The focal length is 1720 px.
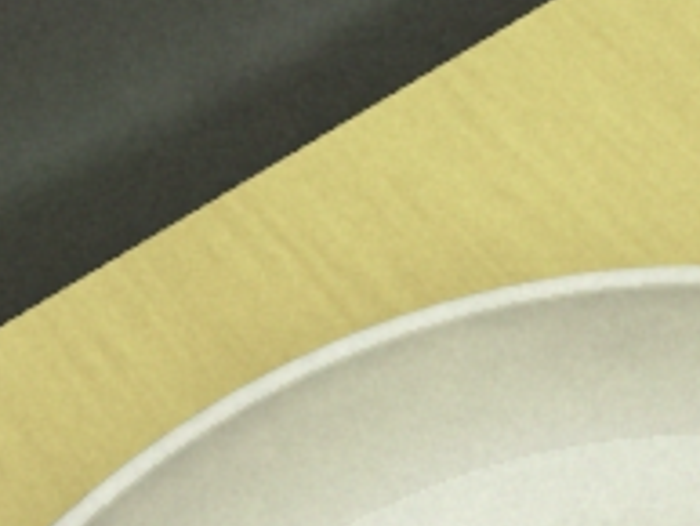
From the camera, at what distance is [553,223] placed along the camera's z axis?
0.942ft

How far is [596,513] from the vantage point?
0.247 meters

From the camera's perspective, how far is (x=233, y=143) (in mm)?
399

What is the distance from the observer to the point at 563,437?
9.81 inches

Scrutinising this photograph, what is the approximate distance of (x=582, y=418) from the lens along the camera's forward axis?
0.249 meters

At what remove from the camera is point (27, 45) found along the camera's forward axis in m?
0.348

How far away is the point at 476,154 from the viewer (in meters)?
0.299

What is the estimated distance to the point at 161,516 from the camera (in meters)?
0.237

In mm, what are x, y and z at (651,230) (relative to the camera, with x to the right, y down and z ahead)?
(50, -6, 283)

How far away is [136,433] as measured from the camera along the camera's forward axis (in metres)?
0.276
